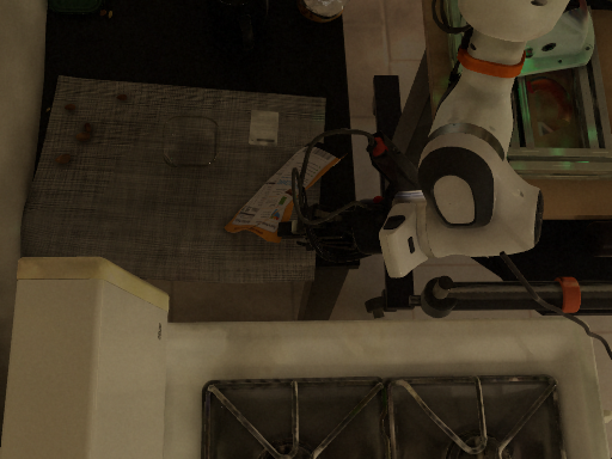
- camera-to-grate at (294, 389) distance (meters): 0.9
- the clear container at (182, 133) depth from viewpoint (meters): 1.2
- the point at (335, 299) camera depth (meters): 1.4
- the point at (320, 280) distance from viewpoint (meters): 1.3
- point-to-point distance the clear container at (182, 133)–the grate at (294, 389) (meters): 0.5
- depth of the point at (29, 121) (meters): 1.2
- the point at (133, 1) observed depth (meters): 1.3
